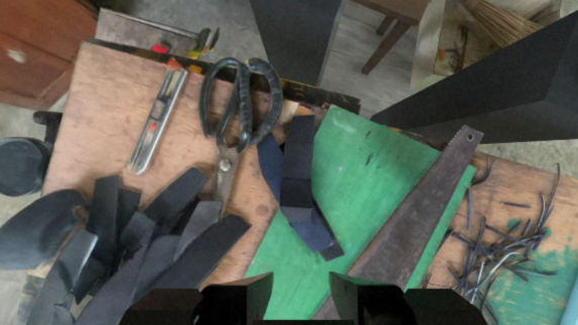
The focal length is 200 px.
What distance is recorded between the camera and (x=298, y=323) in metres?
0.093

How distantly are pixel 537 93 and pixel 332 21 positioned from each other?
32.2 cm

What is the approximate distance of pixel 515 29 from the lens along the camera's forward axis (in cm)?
79.1

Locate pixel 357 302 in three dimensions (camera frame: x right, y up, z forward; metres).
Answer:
(0.043, -0.085, 0.119)

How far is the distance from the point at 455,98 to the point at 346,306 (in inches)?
20.82

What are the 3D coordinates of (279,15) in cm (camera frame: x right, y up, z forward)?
(-1.3, 24.0, 31.5)

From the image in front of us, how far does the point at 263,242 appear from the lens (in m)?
0.275

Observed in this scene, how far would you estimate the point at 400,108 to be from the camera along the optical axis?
2.343ft

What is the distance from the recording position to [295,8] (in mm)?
284

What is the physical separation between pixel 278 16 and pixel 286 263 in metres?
0.382

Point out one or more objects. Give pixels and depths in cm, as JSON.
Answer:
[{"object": "black rubber strip", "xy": [295, 149], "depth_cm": 26.2}, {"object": "black-handled scissors", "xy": [226, 157], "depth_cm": 27.1}, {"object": "green board", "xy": [363, 190], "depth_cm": 26.5}, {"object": "rusty hand saw", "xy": [412, 230], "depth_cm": 26.1}, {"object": "dark grey oval scrap", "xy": [33, 236], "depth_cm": 24.7}]

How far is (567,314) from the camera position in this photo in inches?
10.29

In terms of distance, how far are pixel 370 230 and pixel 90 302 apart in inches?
12.97

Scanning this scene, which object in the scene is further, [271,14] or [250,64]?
[271,14]

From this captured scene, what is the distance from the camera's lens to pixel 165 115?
275 mm

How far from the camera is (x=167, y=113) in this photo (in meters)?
0.275

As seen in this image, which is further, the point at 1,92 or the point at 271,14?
the point at 1,92

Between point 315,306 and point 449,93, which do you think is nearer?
point 315,306
